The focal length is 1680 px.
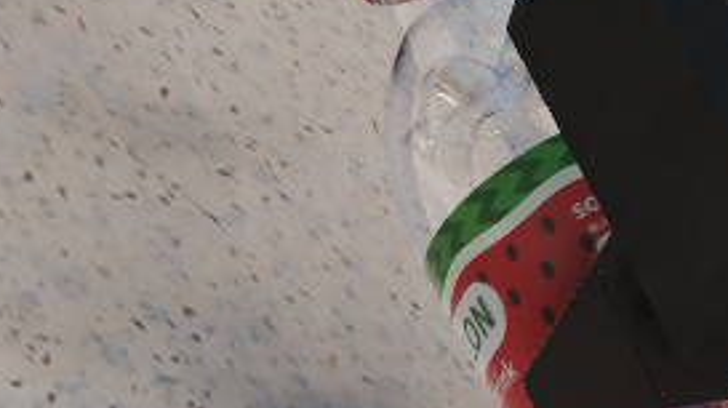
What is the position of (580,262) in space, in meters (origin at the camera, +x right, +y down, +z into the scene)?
(0.039, 0.011, 0.301)

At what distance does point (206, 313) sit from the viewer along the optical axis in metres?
0.351

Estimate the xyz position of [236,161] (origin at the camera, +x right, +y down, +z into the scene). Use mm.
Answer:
(-31, -10, 403)

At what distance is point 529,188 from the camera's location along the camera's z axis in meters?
0.309

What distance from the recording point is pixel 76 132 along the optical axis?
36.4 cm

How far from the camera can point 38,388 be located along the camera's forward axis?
30.0 cm

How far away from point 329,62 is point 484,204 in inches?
6.87

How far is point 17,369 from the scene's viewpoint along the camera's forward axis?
299 mm

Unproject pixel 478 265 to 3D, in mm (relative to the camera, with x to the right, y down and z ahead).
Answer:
(21, 11, 314)

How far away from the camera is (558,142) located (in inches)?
12.20

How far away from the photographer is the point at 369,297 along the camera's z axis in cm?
40.3

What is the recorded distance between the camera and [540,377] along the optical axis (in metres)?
0.303

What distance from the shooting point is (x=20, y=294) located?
0.313m
